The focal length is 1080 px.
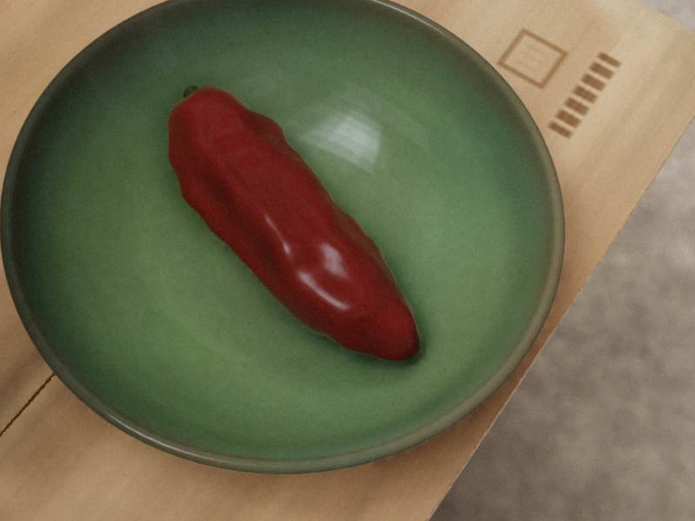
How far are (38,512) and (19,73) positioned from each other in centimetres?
19.7

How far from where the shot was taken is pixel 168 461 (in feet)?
1.327

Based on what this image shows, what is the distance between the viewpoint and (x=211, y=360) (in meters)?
0.407

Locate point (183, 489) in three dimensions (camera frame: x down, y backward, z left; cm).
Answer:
(8.5, -40.0, 6.1)

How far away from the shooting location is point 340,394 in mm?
398

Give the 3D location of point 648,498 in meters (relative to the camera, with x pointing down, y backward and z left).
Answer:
(0.190, -0.862, -0.241)

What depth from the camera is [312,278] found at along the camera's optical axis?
1.279 ft

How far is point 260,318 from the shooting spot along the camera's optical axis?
0.421 metres

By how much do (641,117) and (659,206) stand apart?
52.3cm

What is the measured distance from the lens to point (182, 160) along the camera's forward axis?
41.7 cm

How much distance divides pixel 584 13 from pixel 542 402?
0.458 metres

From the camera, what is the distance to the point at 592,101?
481 mm

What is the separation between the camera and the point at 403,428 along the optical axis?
1.195 ft

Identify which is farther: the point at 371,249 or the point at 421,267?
the point at 421,267

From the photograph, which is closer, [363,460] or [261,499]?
[363,460]

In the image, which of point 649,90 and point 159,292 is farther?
point 649,90

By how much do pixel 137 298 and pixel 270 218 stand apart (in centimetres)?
6.3

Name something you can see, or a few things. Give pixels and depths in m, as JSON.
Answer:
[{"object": "red pepper", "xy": [332, 287], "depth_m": 0.390}]
